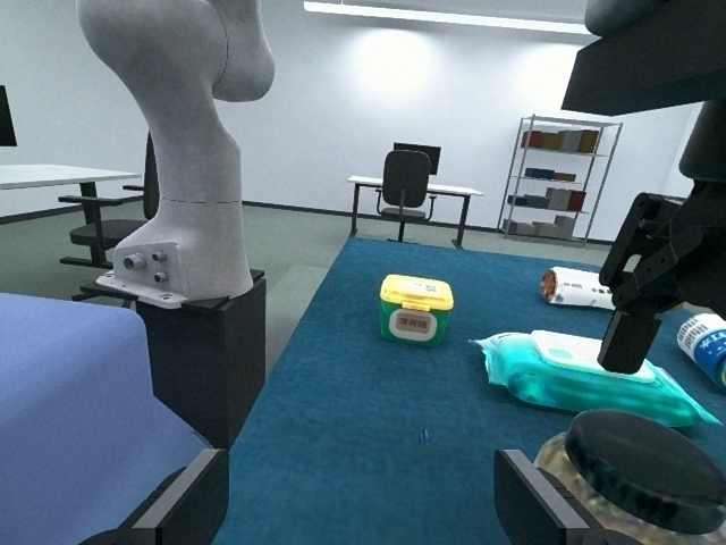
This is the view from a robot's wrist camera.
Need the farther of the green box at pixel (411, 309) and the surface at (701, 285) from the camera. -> The green box at pixel (411, 309).
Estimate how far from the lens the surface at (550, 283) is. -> 62.3 cm.
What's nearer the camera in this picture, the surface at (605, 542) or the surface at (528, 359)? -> The surface at (605, 542).
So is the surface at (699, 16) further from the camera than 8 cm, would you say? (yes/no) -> Yes.
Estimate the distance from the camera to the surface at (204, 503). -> 9.5 cm.
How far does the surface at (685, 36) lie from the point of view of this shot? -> 10.0 cm.
